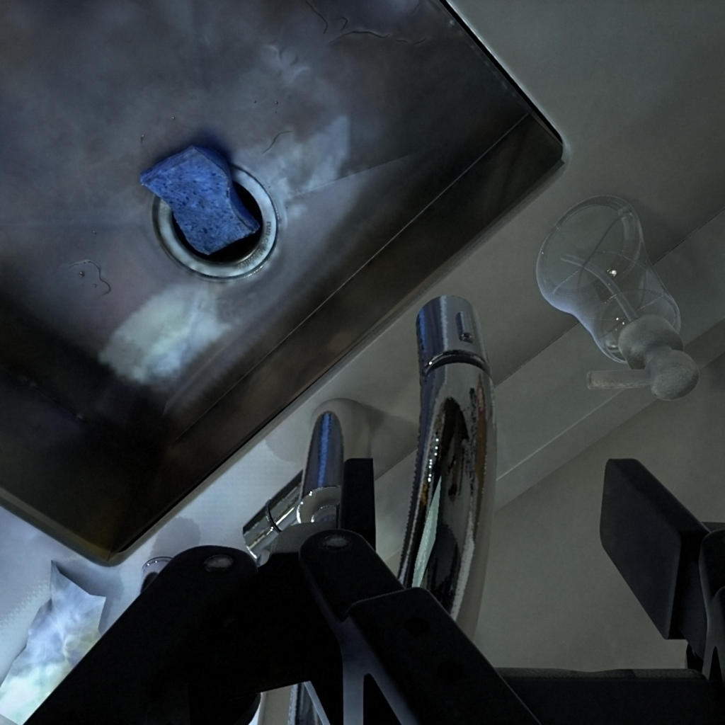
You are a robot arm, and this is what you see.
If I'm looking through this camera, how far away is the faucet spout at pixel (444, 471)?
About 22.8 centimeters
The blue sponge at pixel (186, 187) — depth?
About 65.3 centimeters
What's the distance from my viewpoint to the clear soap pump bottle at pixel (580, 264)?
About 45.9 centimeters
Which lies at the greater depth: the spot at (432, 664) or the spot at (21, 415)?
The spot at (21, 415)
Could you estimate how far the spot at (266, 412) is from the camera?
About 62.9 centimeters
